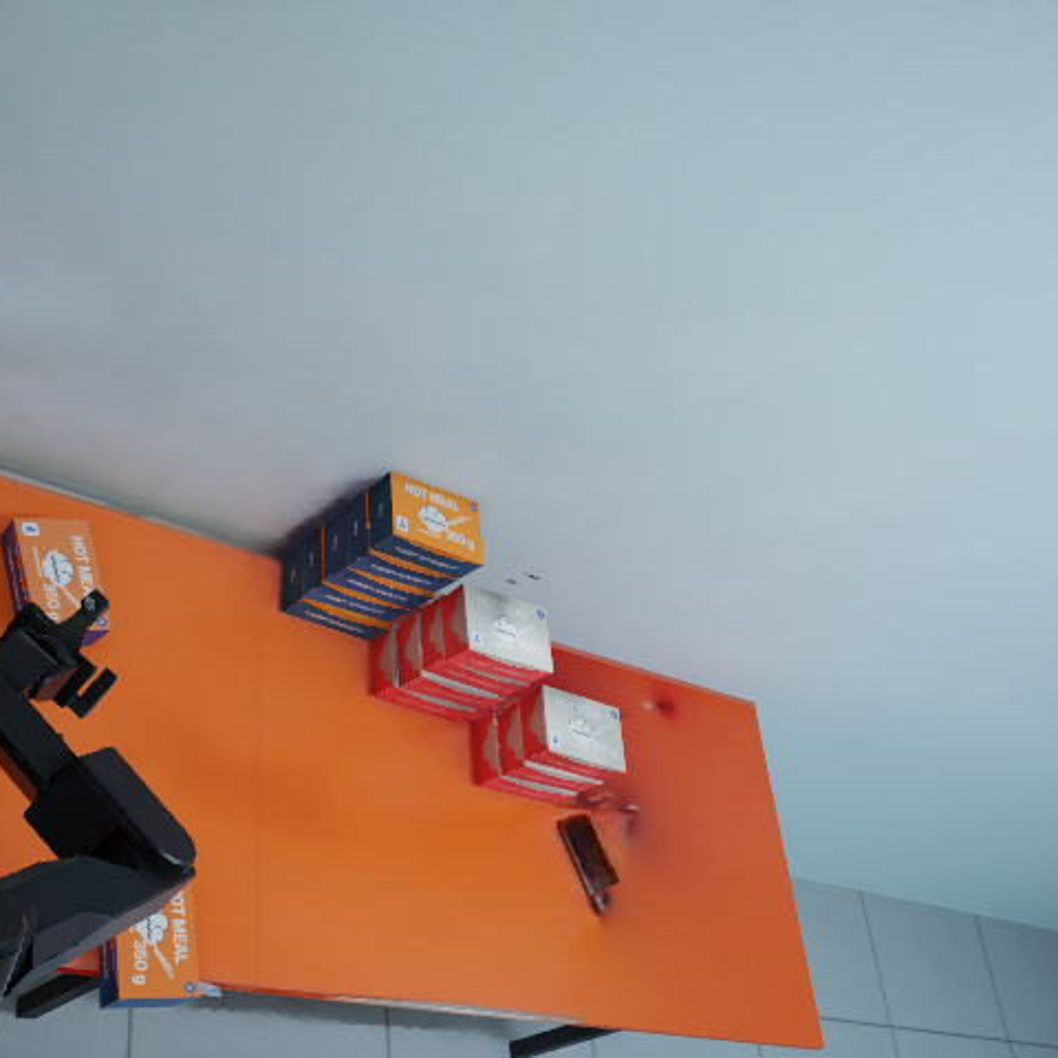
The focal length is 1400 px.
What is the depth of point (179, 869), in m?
1.510
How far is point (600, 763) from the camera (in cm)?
227.7
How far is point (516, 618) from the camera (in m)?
2.218
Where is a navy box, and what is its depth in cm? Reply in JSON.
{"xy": [294, 598], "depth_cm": 222.4}
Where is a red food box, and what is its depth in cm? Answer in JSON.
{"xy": [468, 640], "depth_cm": 212.9}
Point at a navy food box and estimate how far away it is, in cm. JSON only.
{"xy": [355, 508], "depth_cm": 214.3}
